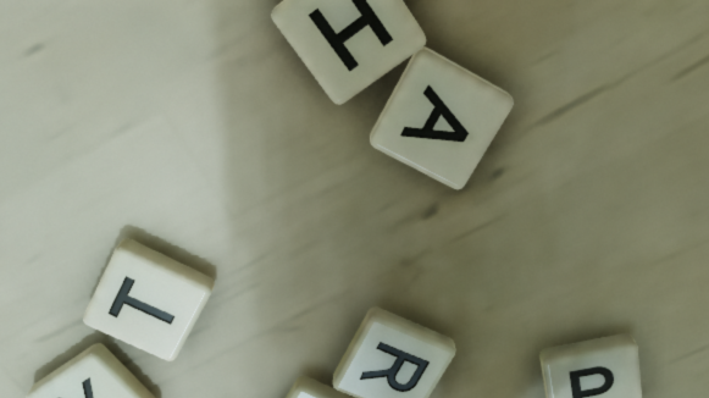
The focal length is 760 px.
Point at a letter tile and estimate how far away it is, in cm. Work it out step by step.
Pixel: (430, 104)
Edges: (413, 168), (468, 70)
Span in pixels = √((468 - 413)² + (168 - 70)²) = 112 px
Actual span ≈ 1.9 cm
Depth = focal length × actual span / span in pixels = 760 × 1.9 / 112 = 12.9 cm
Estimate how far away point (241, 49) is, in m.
0.129
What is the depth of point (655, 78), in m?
0.134
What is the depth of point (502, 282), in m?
0.149
